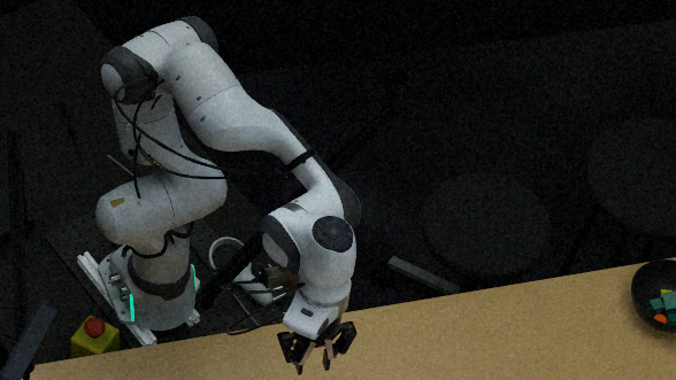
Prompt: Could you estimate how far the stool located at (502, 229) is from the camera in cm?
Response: Estimated at 415 cm.

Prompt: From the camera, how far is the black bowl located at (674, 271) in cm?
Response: It's about 337 cm away.

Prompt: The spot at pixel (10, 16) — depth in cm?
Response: I'd estimate 381 cm.

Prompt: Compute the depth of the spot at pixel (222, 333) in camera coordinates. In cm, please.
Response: It's 322 cm away.

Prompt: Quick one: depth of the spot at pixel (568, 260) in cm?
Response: Maybe 443 cm.

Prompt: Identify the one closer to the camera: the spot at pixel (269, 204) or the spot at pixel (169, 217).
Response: The spot at pixel (169, 217) is nearer the lens.

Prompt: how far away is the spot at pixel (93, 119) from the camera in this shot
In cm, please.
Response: Approximately 364 cm.

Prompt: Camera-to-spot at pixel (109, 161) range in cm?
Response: Approximately 357 cm.

